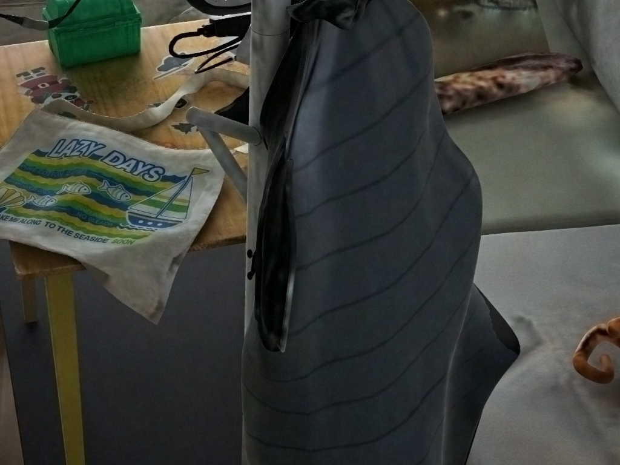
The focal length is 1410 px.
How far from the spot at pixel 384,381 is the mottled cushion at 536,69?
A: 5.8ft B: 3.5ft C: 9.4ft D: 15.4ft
A

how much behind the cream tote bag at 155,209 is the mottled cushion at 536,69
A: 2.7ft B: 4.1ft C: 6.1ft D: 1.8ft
B

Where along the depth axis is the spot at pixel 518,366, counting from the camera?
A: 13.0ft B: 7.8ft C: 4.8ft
B

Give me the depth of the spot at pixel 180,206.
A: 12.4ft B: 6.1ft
B

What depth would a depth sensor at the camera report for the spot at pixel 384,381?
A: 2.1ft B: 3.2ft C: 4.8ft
C

